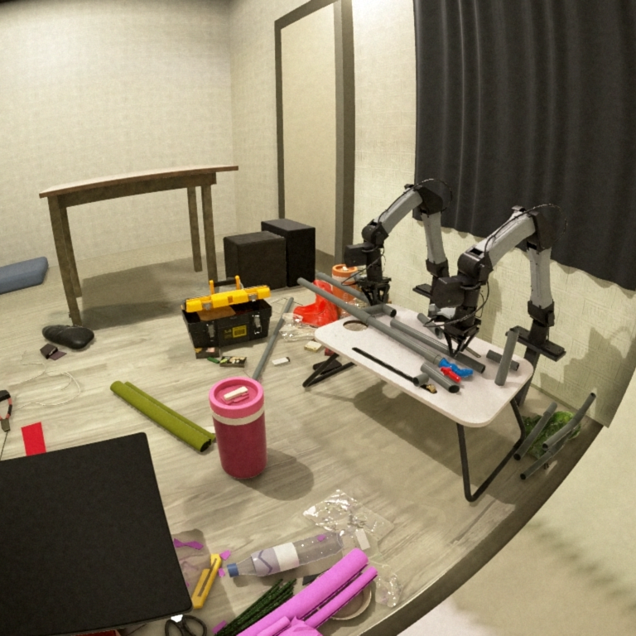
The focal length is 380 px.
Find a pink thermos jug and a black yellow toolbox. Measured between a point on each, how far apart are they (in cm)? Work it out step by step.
Pink thermos jug: at (247, 454), depth: about 89.8 cm
Black yellow toolbox: at (235, 330), depth: about 156.8 cm
Gap in the image plane: about 30.5 cm
Depth gap = 156.8 - 89.8 = 67.0 cm
Straight-line distance = sqrt(gap in the image plane^2 + depth gap^2) = sqrt(30.5^2 + 67.0^2) = 73.6 cm
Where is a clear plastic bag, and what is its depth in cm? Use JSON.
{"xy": [291, 327], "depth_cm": 169.7}
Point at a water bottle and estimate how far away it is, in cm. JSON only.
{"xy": [279, 554], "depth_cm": 67.8}
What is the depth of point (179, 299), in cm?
208.9
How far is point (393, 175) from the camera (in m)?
1.686
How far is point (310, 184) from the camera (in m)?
2.335
